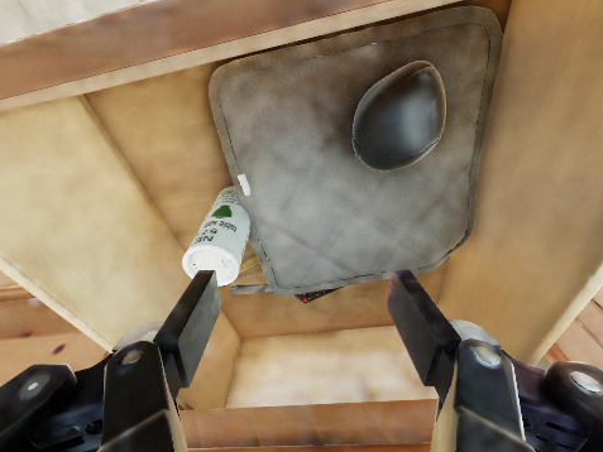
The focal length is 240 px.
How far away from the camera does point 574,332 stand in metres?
0.213

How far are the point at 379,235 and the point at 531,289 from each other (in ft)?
0.382

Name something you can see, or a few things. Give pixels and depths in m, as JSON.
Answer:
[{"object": "white container", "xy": [229, 220], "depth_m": 0.197}]

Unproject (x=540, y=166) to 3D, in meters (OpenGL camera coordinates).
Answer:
(0.156, 0.039, -0.160)

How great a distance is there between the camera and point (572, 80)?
134 mm

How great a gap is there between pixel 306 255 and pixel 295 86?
146 millimetres

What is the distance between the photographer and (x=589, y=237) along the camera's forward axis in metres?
0.136

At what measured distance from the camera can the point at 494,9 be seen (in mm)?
166

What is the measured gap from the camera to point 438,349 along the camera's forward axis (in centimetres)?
7.0

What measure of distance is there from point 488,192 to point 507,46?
4.23 inches

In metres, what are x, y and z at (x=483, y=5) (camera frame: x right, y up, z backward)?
(0.122, 0.149, -0.165)

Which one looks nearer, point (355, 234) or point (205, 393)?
point (355, 234)

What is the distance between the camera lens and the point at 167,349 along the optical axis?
2.68 inches

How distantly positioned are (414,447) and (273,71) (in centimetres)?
28.5

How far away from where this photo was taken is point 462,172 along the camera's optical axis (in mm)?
220

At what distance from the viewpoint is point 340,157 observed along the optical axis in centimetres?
20.7

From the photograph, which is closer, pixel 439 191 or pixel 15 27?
pixel 439 191

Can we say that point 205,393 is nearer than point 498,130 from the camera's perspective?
No
